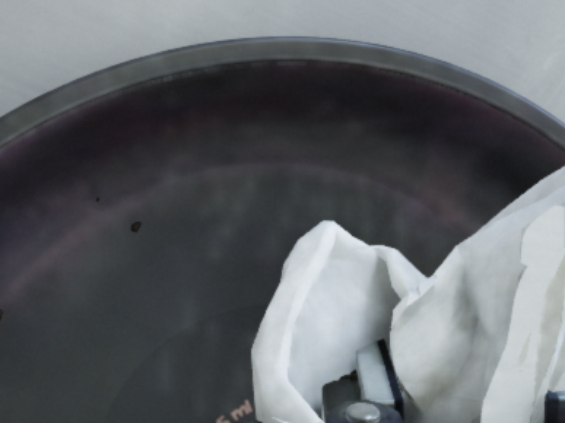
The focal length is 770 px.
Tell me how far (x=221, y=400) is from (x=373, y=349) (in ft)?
0.468

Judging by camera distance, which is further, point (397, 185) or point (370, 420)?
point (397, 185)

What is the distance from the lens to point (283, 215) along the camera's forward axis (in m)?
0.276

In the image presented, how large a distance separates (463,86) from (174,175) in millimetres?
103

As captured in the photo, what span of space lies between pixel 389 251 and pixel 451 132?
0.122 meters

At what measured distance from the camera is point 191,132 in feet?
0.848

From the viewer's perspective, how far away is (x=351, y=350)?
150 millimetres

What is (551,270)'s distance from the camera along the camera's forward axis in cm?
12.7

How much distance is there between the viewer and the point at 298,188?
0.905ft

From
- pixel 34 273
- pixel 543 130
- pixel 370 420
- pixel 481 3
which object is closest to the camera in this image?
pixel 370 420

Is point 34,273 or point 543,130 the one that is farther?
point 34,273

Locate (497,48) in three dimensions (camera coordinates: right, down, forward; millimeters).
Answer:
(81, -61, 287)

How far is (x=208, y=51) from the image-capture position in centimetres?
21.1

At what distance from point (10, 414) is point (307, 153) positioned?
138 mm

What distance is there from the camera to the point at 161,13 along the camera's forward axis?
26.2 cm

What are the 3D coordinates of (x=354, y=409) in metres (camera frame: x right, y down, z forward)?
(0.011, 0.031, 0.122)

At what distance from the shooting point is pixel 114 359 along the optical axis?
27.1 centimetres
